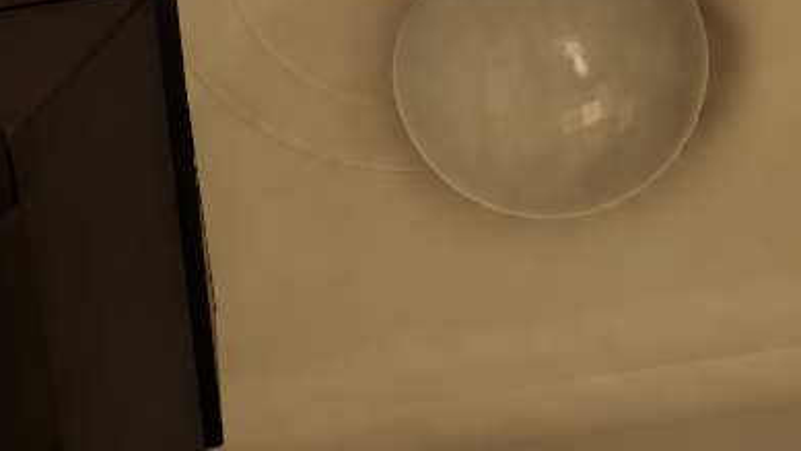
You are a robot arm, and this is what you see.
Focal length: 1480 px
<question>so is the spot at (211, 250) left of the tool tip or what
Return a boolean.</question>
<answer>true</answer>
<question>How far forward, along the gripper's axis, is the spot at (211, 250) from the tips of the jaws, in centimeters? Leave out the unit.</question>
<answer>8.6</answer>
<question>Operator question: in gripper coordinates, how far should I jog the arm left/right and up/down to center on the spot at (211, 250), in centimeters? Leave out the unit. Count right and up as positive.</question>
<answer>-4.3, -5.9</answer>
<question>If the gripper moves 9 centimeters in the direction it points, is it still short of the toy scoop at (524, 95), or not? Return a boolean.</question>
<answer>false</answer>
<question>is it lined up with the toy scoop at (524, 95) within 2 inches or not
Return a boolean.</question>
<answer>true</answer>
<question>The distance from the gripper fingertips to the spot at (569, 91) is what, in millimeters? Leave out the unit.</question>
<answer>68</answer>
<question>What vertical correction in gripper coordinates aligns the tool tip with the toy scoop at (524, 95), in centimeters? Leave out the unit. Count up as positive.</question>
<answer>-2.7</answer>
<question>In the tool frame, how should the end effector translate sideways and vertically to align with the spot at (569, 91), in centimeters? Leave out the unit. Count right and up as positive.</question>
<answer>0.2, -2.6</answer>
